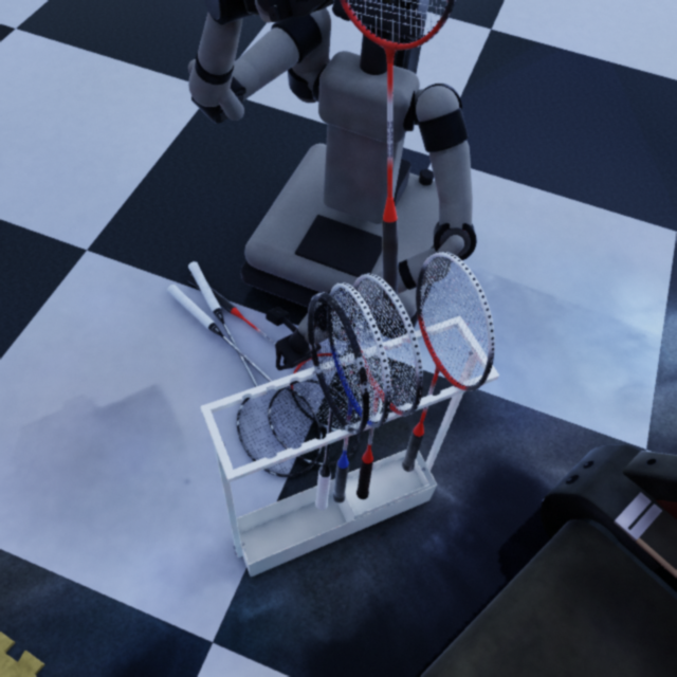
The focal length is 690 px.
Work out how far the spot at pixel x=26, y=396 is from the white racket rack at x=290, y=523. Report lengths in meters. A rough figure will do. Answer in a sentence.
Between the spot at pixel x=26, y=396 and the white racket rack at x=290, y=523, the distance is 0.7 m.
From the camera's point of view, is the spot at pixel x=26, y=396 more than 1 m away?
yes
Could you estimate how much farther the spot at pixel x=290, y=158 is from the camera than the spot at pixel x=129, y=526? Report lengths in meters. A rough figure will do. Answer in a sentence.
In this image, the spot at pixel x=290, y=158 is behind the spot at pixel x=129, y=526 by roughly 0.7 m.
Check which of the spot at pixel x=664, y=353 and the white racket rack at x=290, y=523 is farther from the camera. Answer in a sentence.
Comparing how far the spot at pixel x=664, y=353 and the white racket rack at x=290, y=523 are from the camera, the farther is the spot at pixel x=664, y=353.
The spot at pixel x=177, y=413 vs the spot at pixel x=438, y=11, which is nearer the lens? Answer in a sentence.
Looking at the spot at pixel x=177, y=413 and the spot at pixel x=438, y=11, what sits nearer the lens is the spot at pixel x=177, y=413.
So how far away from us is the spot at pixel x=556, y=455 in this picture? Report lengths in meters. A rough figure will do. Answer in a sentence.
The spot at pixel x=556, y=455 lies at roughly 1.7 m from the camera.
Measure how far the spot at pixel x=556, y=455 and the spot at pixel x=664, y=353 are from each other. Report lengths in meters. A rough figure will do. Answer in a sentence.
The spot at pixel x=556, y=455 and the spot at pixel x=664, y=353 sit about 0.5 m from each other.
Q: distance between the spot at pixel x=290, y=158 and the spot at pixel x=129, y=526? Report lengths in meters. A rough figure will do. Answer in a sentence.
The Euclidean distance from the spot at pixel x=290, y=158 to the spot at pixel x=129, y=526 measures 1.3 m.
